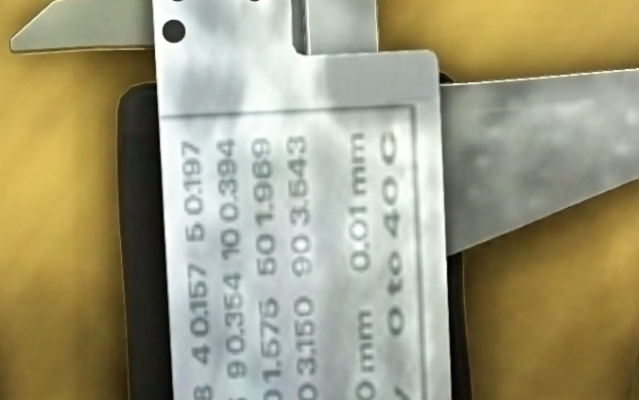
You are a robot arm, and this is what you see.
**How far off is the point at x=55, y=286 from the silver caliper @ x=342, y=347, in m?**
0.031 m

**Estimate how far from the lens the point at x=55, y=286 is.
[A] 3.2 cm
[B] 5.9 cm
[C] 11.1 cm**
[C]

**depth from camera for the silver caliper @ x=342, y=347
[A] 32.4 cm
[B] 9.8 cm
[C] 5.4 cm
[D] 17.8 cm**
[B]

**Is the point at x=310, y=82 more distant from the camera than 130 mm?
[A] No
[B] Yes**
[A]

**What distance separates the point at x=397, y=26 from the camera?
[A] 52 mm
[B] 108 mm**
[B]

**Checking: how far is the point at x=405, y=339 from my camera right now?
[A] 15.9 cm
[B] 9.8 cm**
[B]

